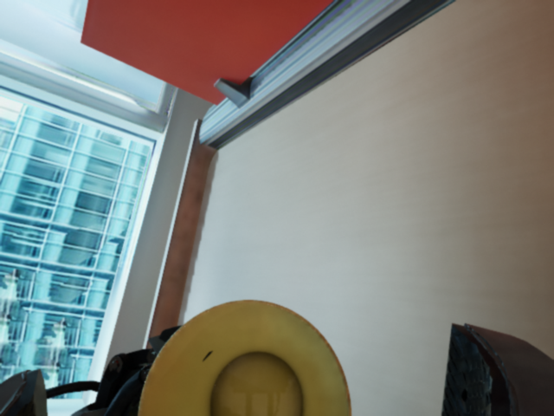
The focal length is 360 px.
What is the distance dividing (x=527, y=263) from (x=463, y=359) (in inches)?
11.10

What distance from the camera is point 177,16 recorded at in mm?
600

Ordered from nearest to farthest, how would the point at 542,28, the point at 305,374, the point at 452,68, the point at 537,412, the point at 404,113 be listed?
the point at 537,412
the point at 305,374
the point at 542,28
the point at 452,68
the point at 404,113

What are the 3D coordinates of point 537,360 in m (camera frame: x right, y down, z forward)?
(0.044, 0.026, 0.061)

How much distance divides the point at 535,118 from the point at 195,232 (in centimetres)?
81.1

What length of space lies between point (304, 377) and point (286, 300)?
371 mm

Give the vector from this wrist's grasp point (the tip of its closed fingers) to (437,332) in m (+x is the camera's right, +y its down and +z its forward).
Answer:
(0.161, 0.072, 0.238)

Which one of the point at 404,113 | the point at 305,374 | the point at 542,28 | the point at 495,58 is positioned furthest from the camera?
the point at 404,113

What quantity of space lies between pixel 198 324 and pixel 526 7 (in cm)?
42.4

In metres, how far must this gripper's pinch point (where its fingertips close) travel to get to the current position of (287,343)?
0.075

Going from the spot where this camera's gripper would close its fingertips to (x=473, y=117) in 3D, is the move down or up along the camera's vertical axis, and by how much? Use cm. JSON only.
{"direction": "up", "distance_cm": 13.9}

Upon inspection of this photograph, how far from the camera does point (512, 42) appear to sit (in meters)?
0.357

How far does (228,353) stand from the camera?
0.193m

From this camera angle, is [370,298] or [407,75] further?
[407,75]

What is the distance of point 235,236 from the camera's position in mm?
757

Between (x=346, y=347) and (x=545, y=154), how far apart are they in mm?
284

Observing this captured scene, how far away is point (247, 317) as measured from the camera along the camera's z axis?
0.517ft

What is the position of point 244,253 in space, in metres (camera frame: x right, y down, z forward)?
(-0.063, 0.089, 0.705)

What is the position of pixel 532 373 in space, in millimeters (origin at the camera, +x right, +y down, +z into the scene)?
(41, 26, 58)

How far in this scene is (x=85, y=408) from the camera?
0.201 metres

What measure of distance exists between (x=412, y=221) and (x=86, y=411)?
338 mm

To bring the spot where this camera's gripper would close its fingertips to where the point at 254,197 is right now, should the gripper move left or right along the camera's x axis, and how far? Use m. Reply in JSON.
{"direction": "left", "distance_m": 0.038}

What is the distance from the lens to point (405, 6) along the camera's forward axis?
47.6 cm

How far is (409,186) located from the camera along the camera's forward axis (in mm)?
416

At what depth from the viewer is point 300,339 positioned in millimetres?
157

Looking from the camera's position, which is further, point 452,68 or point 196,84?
point 196,84

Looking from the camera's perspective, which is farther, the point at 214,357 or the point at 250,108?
the point at 250,108
